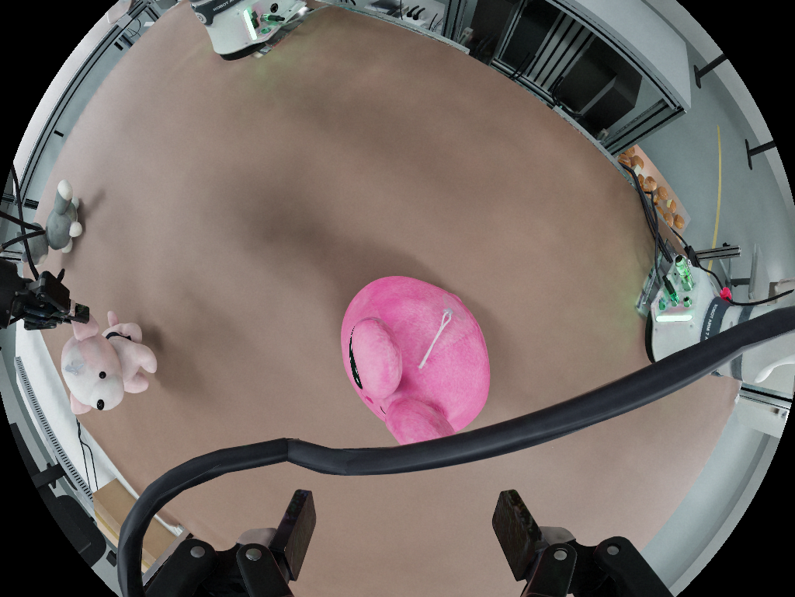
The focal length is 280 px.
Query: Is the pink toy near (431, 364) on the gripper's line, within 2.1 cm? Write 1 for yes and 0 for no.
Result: 0
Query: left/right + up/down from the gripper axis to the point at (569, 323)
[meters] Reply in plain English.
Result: Aligning the claw with the point at (569, 323) in the gripper's own frame takes 0.260 m to the right and 0.045 m up.
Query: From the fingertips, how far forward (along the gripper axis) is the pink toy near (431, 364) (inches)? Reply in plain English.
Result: Only counting the approach direction, the pink toy near (431, 364) is forward of the fingertip plane by 4.6 in.
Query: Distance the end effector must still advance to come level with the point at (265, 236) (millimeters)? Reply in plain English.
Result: Depth-wise, along the approach, the point at (265, 236) lies in front of the fingers by 266 mm.
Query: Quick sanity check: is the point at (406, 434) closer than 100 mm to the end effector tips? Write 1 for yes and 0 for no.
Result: 1
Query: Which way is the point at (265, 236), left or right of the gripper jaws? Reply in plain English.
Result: To center on the point at (265, 236), the arm must translate left.
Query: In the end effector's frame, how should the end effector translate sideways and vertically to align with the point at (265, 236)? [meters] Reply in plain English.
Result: Aligning the claw with the point at (265, 236) in the end effector's frame takes 0.193 m to the left and 0.173 m up.
